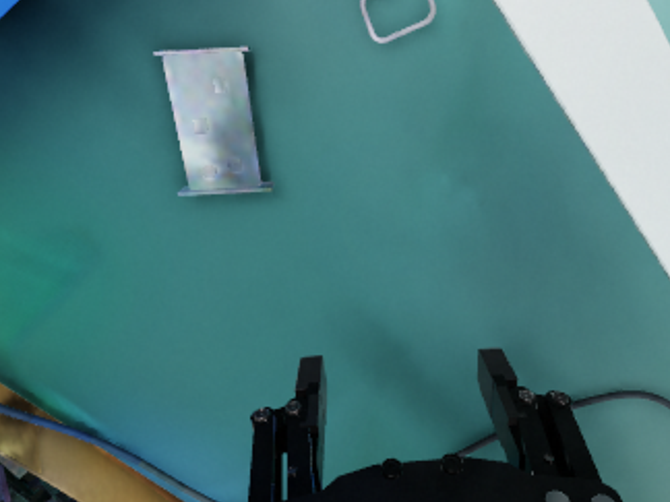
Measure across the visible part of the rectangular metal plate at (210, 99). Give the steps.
Actual size ~ 6.3 cm
Opposite edges: (202, 49), (226, 193)
Apparent size = sqrt((226 - 202)**2 + (193 - 49)**2) = 146 px
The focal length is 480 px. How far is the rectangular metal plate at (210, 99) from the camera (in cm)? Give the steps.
Depth = focal length * actual size / apparent size = 480 * 6.3 / 146 = 20.7 cm
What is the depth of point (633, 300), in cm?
27.6
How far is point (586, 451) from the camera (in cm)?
13.1
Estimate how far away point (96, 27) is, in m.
0.206
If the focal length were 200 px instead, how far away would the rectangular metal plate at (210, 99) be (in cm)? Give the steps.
Depth = focal length * actual size / apparent size = 200 * 6.3 / 146 = 8.6 cm
